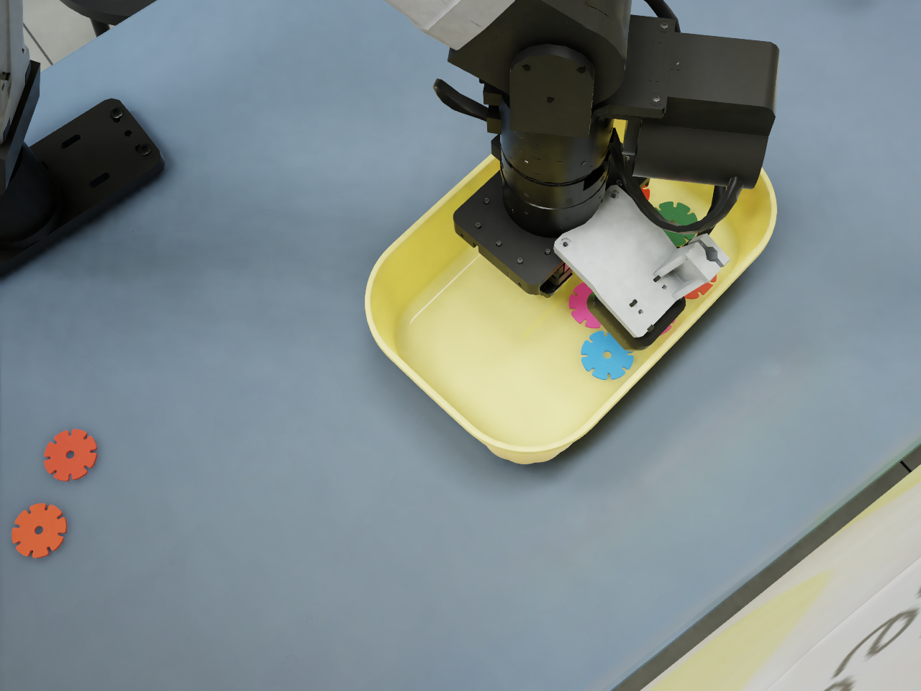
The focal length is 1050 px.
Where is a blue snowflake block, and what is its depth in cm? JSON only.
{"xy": [607, 368], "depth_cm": 65.5}
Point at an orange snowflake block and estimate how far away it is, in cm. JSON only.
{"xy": [62, 439], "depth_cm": 65.8}
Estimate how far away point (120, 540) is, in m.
0.635
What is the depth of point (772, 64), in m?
0.466
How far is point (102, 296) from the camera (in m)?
0.698
